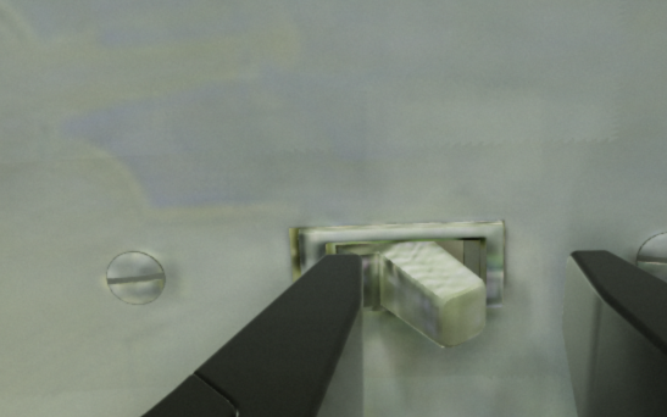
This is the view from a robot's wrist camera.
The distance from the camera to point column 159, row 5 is 110 mm.
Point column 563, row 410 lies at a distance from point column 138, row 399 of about 52 mm.
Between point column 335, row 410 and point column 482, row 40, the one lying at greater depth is point column 482, row 40.
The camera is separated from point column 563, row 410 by 128 mm.
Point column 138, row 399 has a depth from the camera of 129 mm.
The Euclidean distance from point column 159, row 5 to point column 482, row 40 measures 34 mm.
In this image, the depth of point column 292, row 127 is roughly 115 mm.
